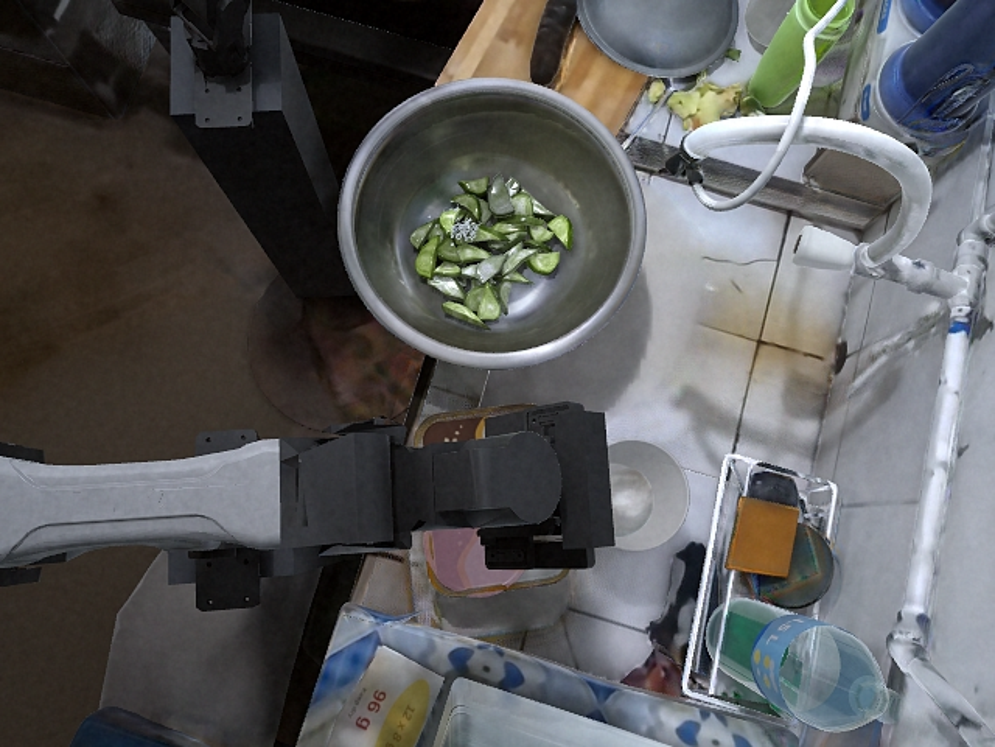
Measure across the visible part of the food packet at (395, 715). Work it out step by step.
Actual size ~ 8.0 cm
Opposite edges: (351, 693), (422, 729)
Size in the image = sqrt((422 - 351)**2 + (729 - 693)**2) = 80 px
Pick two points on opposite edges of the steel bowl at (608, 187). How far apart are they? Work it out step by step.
Actual size ~ 34.5 cm
Opposite edges: (337, 224), (646, 224)
Size in the image = 646 - 337 = 309 px
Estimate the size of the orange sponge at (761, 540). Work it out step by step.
Actual size ~ 8.2 cm
Opposite edges: (755, 573), (770, 501)
Size in the image = sqrt((770 - 755)**2 + (573 - 501)**2) = 74 px
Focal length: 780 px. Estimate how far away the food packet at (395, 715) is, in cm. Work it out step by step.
Depth = focal length * actual size / size in the image = 780 * 8.0 / 80 = 78.0 cm
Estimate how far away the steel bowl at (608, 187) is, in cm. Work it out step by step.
Depth = focal length * actual size / size in the image = 780 * 34.5 / 309 = 87.1 cm
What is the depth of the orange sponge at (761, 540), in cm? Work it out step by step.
Depth = focal length * actual size / size in the image = 780 * 8.2 / 74 = 86.4 cm
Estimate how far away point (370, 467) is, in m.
0.47
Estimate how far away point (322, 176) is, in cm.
132.9
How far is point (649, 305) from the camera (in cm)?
103.9
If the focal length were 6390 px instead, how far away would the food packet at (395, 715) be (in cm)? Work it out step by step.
Depth = focal length * actual size / size in the image = 6390 * 8.0 / 80 = 639.0 cm
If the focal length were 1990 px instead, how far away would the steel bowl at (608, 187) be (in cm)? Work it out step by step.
Depth = focal length * actual size / size in the image = 1990 * 34.5 / 309 = 222.2 cm
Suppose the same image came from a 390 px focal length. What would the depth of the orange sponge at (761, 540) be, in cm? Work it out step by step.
Depth = focal length * actual size / size in the image = 390 * 8.2 / 74 = 43.2 cm
